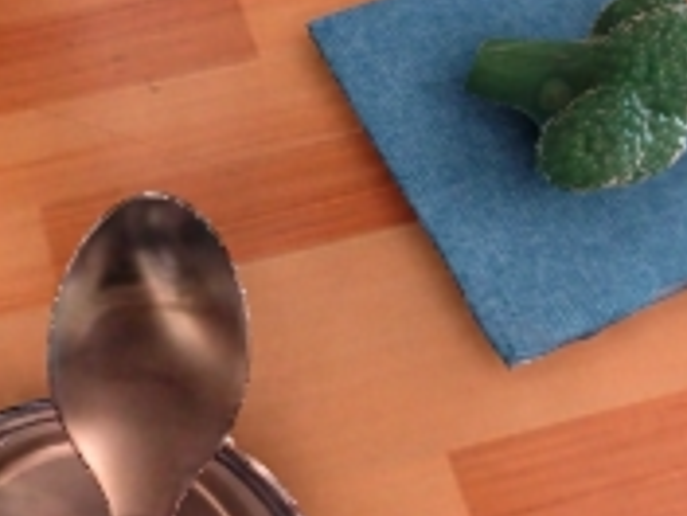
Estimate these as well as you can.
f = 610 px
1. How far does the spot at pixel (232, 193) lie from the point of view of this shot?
6.8 inches.
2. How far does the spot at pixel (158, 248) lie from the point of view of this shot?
3.7 inches.
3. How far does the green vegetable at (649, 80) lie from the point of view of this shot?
6.9 inches.
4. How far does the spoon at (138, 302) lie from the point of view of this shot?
3.7 inches.
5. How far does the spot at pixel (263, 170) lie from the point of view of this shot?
7.0 inches.
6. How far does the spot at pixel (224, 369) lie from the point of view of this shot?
3.8 inches.
